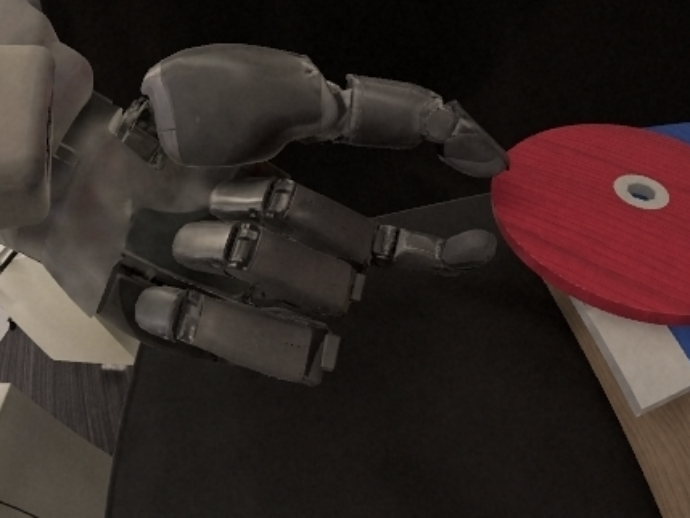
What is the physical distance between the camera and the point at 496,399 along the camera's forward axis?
0.497 feet

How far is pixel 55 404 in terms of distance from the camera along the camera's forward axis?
122.5 cm

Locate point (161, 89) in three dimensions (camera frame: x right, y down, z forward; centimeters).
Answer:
(-5.8, -5.1, 10.7)

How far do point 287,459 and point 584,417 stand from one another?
12.7 centimetres

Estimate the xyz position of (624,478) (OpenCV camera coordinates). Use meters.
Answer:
(0.103, 0.085, 0.108)

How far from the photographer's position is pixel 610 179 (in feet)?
0.43

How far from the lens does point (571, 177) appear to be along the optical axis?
13.8 cm

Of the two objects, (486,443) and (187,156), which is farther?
(486,443)

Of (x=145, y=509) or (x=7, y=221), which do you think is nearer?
(x=7, y=221)

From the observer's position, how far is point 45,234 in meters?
0.10

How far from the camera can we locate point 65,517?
1.979 ft

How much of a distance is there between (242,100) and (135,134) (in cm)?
4.5

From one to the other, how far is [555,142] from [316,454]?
0.18 meters

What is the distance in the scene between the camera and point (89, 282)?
0.11 meters

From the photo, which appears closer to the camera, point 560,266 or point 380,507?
point 560,266

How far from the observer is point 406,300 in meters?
0.21

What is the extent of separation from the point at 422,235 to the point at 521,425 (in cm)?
9.3
